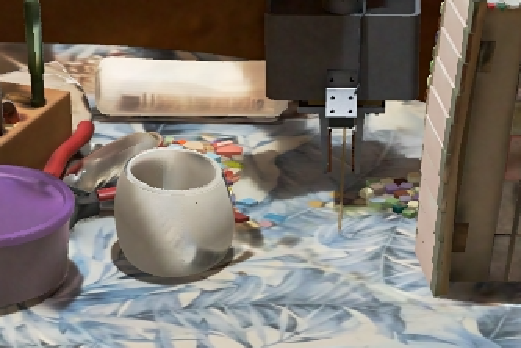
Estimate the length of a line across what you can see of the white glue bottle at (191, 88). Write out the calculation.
Physical size ≈ 5.2 cm
Endpoints: (191, 61), (191, 116)
Size in the image = 116 − 61 = 55 px
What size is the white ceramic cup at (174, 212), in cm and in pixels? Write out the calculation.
Physical size ≈ 10.3 cm
Endpoints: (114, 212), (232, 212)
Size in the image = 232 − 114 = 118 px
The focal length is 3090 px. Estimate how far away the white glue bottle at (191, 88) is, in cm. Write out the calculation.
Depth = focal length × physical size ÷ size in the image = 3090 × 5.2 ÷ 55 = 292.1 cm
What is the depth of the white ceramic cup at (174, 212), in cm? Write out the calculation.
Depth = focal length × physical size ÷ size in the image = 3090 × 10.3 ÷ 118 = 269.7 cm
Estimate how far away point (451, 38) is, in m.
2.597
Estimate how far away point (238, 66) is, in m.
2.963
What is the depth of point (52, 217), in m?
2.654
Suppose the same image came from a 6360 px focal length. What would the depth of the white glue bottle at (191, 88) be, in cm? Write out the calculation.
Depth = focal length × physical size ÷ size in the image = 6360 × 5.2 ÷ 55 = 601.3 cm
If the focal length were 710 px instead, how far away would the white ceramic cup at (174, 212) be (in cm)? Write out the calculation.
Depth = focal length × physical size ÷ size in the image = 710 × 10.3 ÷ 118 = 62.0 cm
